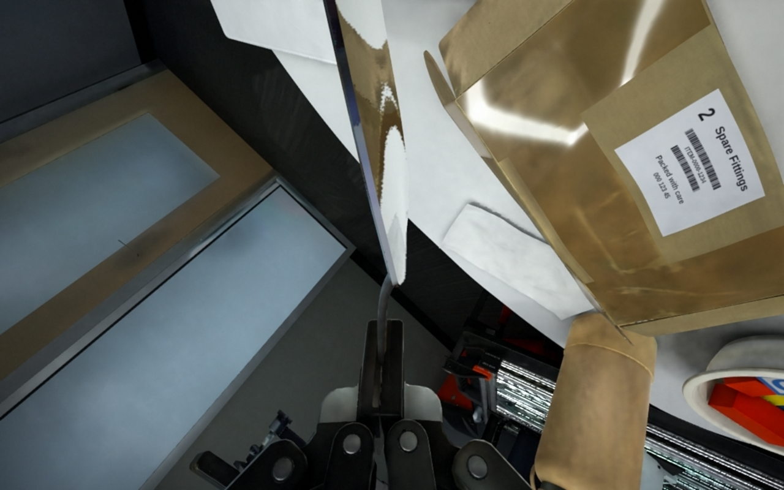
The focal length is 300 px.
**Question:** Determine if the long red block located at 771,425 is positioned left of the end effector. Format: JSON
**Answer:** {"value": false}

**Question:** How far ahead of the fingertips is the white napkin located at 494,241, measured along the gripper's pointing direction, in millimetres? Format: JSON
**Answer:** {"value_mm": 238}

**Question:** Going 20 mm along the direction the fingers point: short of the long red block located at 771,425 still? Format: JSON
**Answer:** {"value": true}

**Question:** Tell me the sideways distance I'd have to cover to line up with the white napkin located at 494,241. Report lengths in millimetres. Format: JSON Positive means right.
**Answer:** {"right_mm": 140}

**Question:** need to line the fingers up with the brown cardboard box located at 636,199, which way, left or right? Format: JSON
**Answer:** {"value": "right"}

